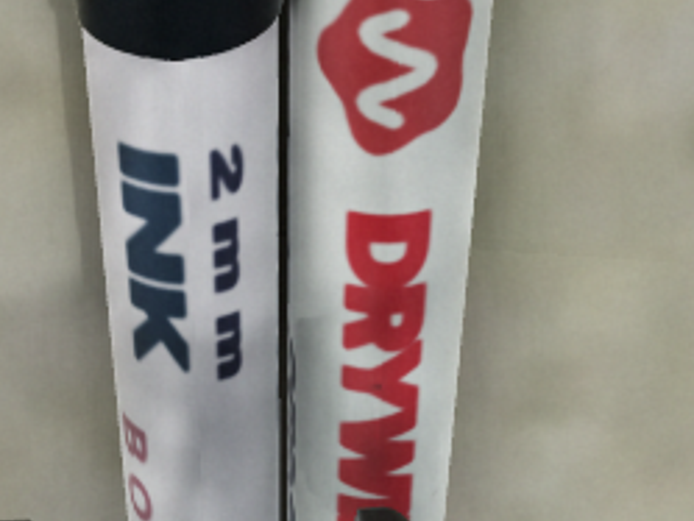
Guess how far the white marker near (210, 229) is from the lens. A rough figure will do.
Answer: about 11 cm
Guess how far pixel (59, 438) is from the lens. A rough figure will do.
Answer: about 15 cm
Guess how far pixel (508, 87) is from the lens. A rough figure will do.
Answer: about 13 cm
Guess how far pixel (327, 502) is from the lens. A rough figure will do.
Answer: about 14 cm
